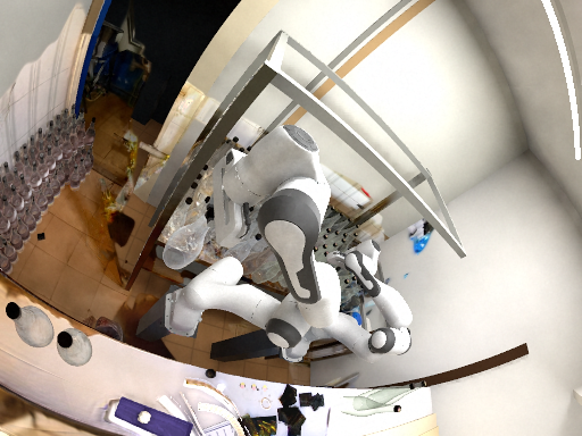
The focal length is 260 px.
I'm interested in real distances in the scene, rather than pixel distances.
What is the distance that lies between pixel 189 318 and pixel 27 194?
1414 mm

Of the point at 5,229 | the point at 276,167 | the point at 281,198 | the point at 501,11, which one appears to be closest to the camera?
the point at 281,198

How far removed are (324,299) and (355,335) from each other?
0.601 m

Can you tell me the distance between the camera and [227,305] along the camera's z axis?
30.85 inches

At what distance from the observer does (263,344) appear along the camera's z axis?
142.1cm

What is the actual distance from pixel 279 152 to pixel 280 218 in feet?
0.367

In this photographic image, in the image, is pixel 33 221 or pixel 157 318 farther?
pixel 33 221

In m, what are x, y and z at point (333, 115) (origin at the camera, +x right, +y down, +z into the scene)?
(0.118, -0.286, 0.679)

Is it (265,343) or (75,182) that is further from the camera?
(75,182)

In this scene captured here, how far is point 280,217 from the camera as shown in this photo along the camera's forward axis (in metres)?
0.370

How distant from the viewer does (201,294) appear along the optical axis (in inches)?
30.01

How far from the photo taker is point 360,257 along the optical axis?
43.70 inches

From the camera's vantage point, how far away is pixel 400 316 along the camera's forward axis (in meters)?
0.887

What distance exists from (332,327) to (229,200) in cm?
83.4

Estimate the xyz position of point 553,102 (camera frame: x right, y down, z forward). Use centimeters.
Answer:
(135.3, -59.6, 75.2)

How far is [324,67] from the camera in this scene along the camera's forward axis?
112.1 centimetres

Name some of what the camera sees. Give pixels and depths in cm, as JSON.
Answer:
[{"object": "clear bottles", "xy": [74, 134], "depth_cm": 140.3}, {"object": "bottle", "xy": [28, 327], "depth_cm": 28.4}]

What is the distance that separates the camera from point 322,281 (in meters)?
0.495
